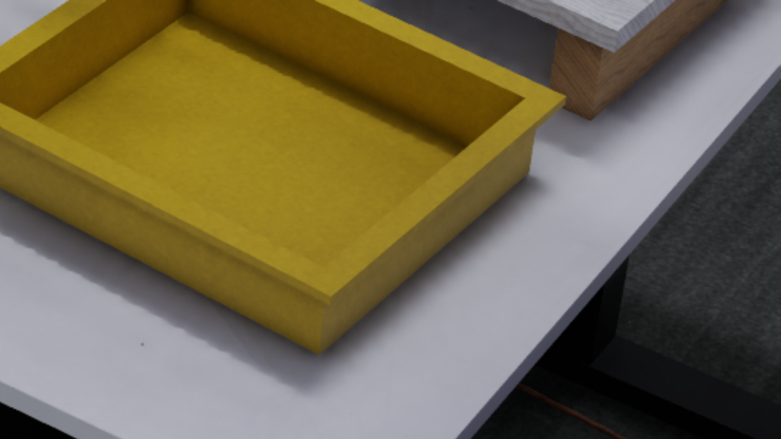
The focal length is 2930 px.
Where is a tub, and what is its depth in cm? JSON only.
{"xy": [405, 128], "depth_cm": 223.3}
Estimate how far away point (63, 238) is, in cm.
211.1
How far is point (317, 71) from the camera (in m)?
2.277
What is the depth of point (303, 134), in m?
2.219
